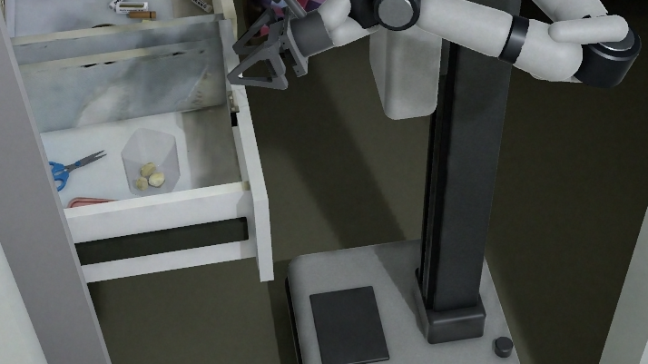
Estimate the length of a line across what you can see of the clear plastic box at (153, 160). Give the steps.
True size: about 9.2 cm
Edges: (123, 164), (177, 157)
Size in pixels = sqrt((177 - 123)^2 + (164 - 157)^2) = 54 px
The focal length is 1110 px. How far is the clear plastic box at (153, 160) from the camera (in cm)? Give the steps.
Distance = focal length * true size / size in pixels = 1110 * 9.2 / 54 = 189.1 cm
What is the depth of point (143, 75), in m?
1.94
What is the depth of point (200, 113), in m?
2.02
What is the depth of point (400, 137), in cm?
316.4
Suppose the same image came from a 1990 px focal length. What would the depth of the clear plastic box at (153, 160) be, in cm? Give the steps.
Distance = focal length * true size / size in pixels = 1990 * 9.2 / 54 = 339.0 cm
